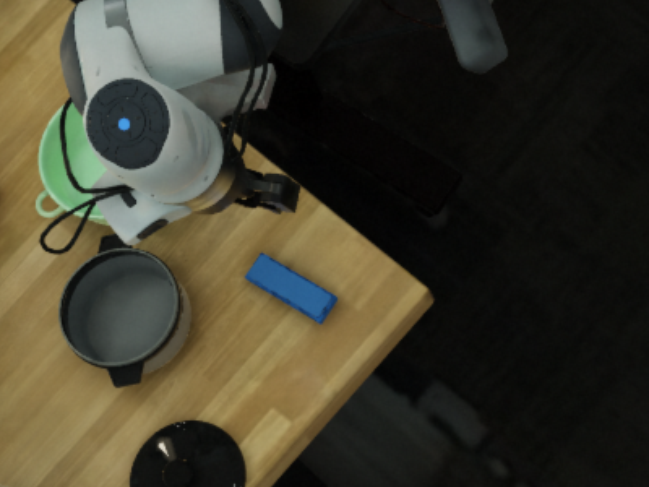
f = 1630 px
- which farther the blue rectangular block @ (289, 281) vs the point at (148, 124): the blue rectangular block @ (289, 281)
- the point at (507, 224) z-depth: 2.46 m
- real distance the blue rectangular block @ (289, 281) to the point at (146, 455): 0.23 m
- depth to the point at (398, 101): 2.56 m
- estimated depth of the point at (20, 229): 1.76 m
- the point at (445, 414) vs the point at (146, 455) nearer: the point at (146, 455)
